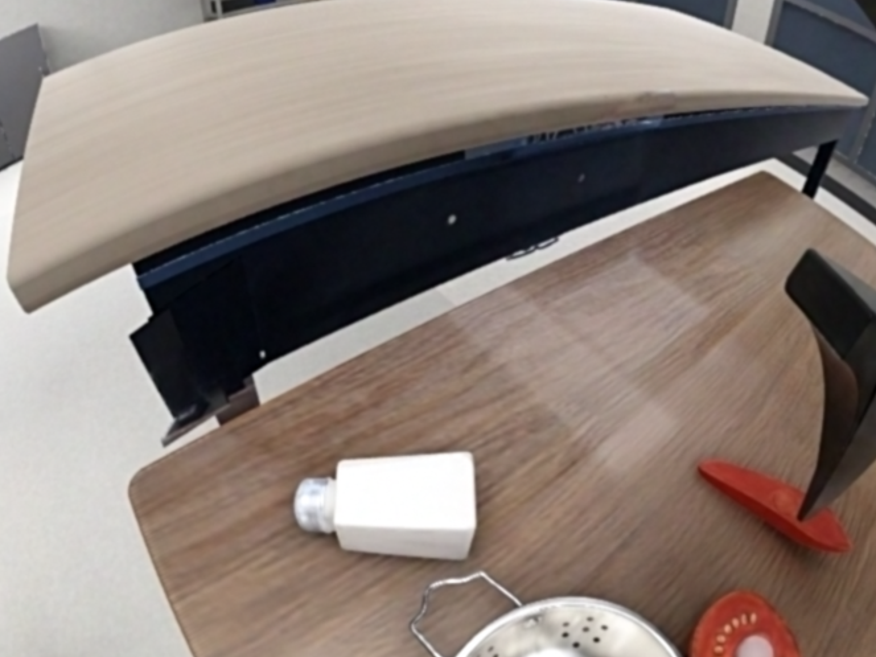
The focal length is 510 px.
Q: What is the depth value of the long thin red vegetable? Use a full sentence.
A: From where the picture was taken, the long thin red vegetable is about 0.208 metres away.
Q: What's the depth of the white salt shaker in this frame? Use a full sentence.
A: Relative to the camera, the white salt shaker sits at a depth of 0.200 metres.
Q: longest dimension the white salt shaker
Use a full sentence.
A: Tip to tip, the white salt shaker measures about 0.075 metres.
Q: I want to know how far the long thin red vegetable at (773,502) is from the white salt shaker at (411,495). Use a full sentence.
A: Measured in 3D, the distance from the long thin red vegetable at (773,502) to the white salt shaker at (411,495) is 0.189 metres.
